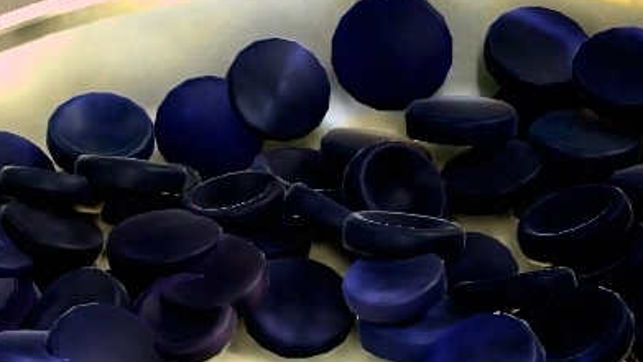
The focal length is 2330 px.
At what distance from the camera does the point at x=324, y=125 appear?
a) 170 millimeters b) 361 millimeters c) 766 millimeters
Answer: b)
Camera-to-point at x=319, y=273 range?
a) 85 millimeters b) 165 millimeters c) 319 millimeters d) 44 millimeters
Answer: c)
Depth reading at the point at x=581, y=305?
a) 837 millimeters b) 302 millimeters c) 503 millimeters d) 1395 millimeters
Answer: b)
Tell me the distance from the viewpoint to the point at x=568, y=13.
a) 545 millimeters b) 223 millimeters c) 349 millimeters d) 142 millimeters
Answer: c)
Give me the depth of the point at x=212, y=219.
a) 1059 millimeters b) 585 millimeters c) 323 millimeters
Answer: c)
